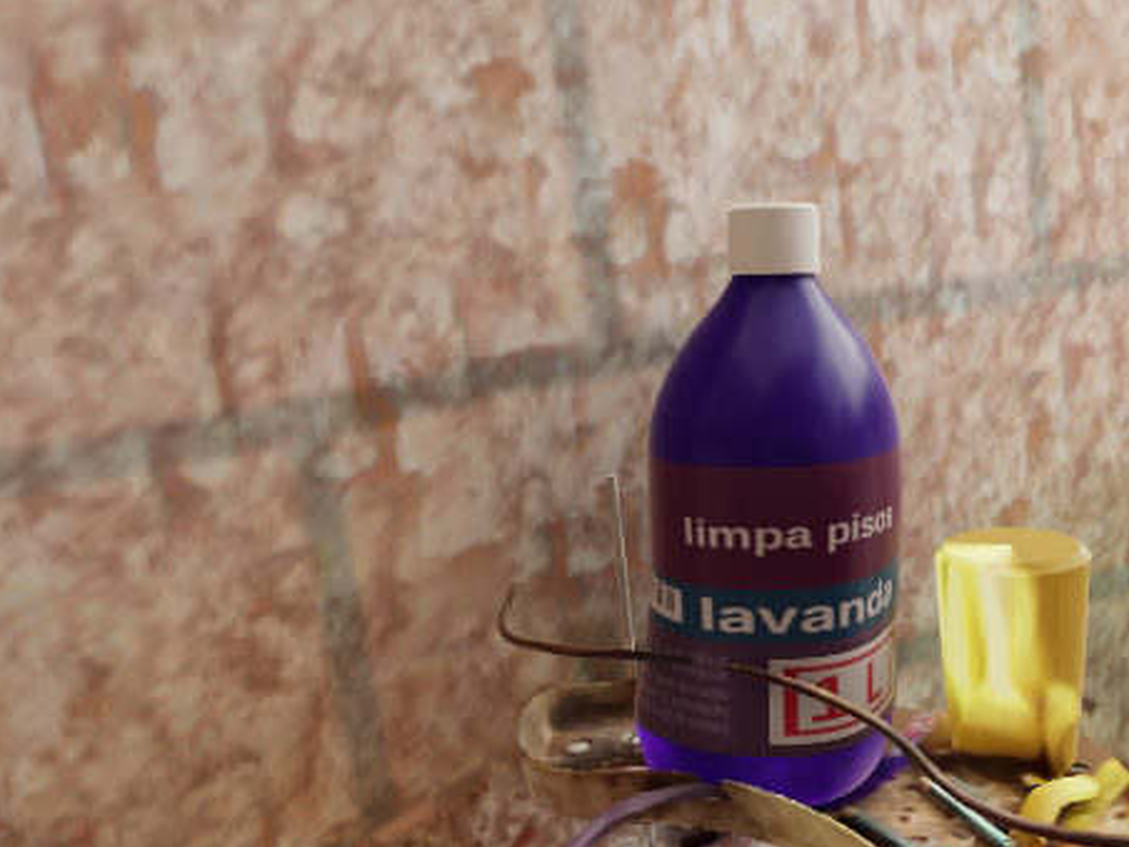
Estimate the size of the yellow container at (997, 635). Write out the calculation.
True size ≈ 10.5 cm
Edges: (1012, 527), (1012, 784)
Apparent size = 784 − 527 = 257 px
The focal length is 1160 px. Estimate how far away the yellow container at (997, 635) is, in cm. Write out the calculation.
Distance = focal length × true size / apparent size = 1160 × 10.5 / 257 = 47.4 cm
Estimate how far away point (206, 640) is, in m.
0.484
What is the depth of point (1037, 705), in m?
0.462
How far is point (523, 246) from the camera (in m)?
0.529
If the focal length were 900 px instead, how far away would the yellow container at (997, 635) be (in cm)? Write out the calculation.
Distance = focal length × true size / apparent size = 900 × 10.5 / 257 = 36.8 cm
